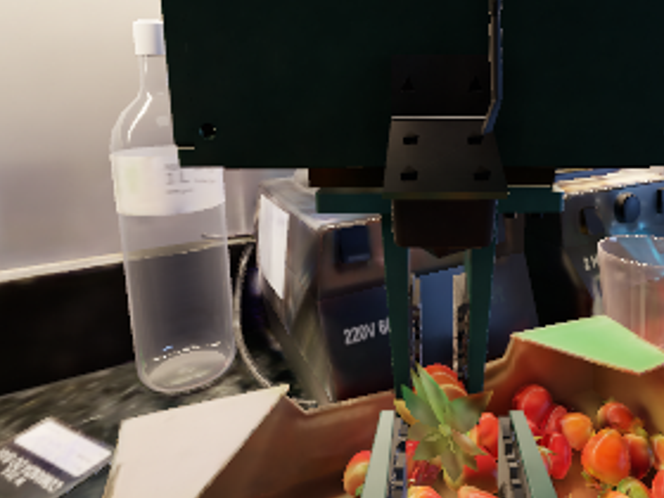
Q1. The clear water bottle at [167, 252] is how far from the camera (mm)?
A1. 419mm

Q2. Let me check the distance from the clear water bottle at [167, 252] to the clear drinking glass at [660, 309]. Report lengths in mm.
A2. 385mm

Q3. camera to the spot at pixel [378, 60] distance pls
Report lengths in mm.
A3. 122mm

Q4. How far away does the spot at pixel [356, 43] sit from the point where this was shot (mm)?
A4. 122mm

